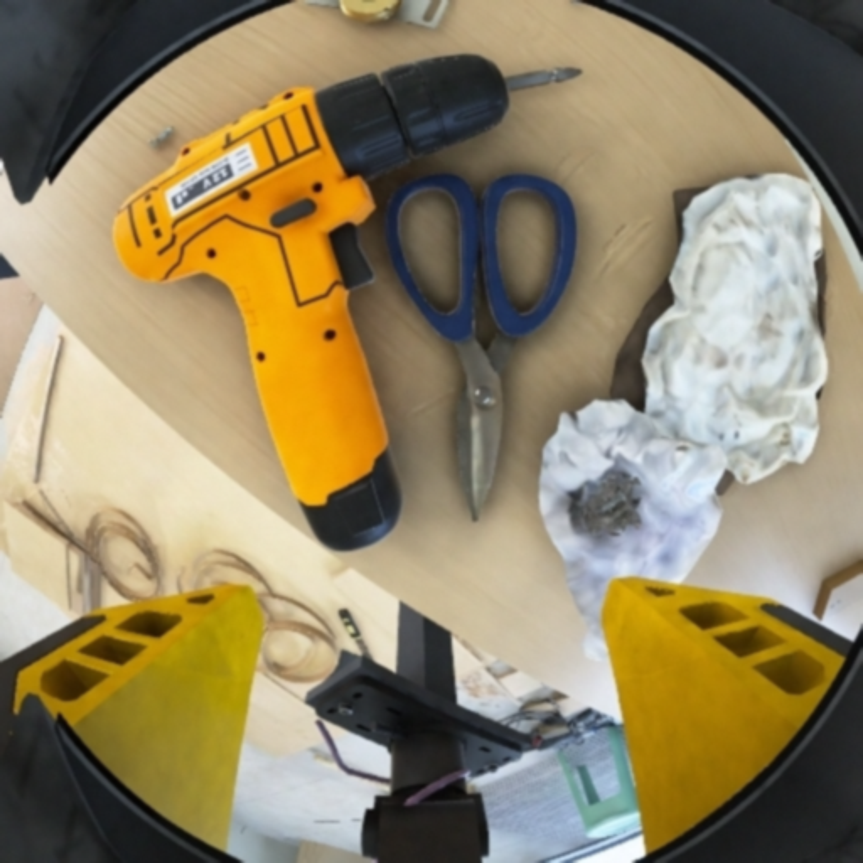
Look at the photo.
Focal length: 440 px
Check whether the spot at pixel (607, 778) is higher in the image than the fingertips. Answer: Nope.
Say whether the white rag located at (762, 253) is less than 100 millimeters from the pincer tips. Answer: nope
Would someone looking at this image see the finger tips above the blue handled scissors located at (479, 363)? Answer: Nope.
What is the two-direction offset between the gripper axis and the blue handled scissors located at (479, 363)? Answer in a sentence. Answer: Shift 23 millimeters right and 20 millimeters up.
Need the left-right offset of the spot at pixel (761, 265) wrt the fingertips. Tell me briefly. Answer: Just about 184 millimeters right.
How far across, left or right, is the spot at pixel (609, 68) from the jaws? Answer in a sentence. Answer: My estimate is 93 millimeters right.
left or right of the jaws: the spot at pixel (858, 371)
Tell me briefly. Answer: right
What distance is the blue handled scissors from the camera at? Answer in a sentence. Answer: The camera is 211 millimeters from the blue handled scissors.
